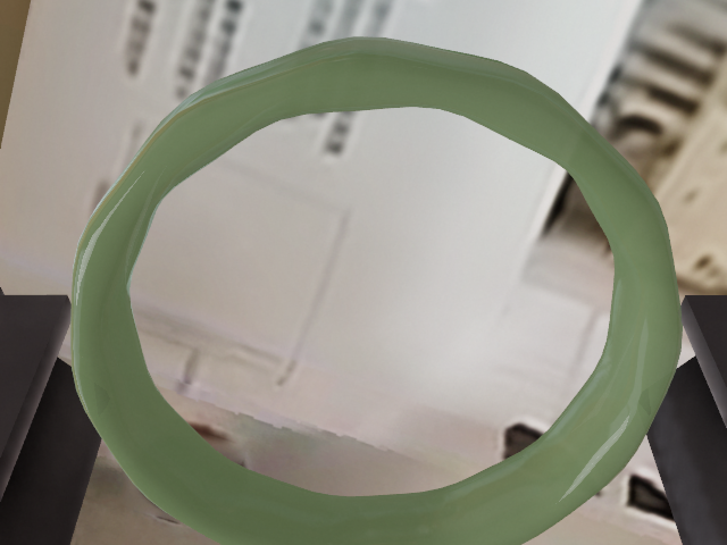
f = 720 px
Range to the green bangle @ (236, 493) (meters)? -> 0.096
Which one is closer to the lens, the surface at (148, 105) or the surface at (31, 417), in this image? -> surface at (31, 417)
If I'm looking through this camera, how far away is the surface at (156, 340) (meters)? -> 0.112
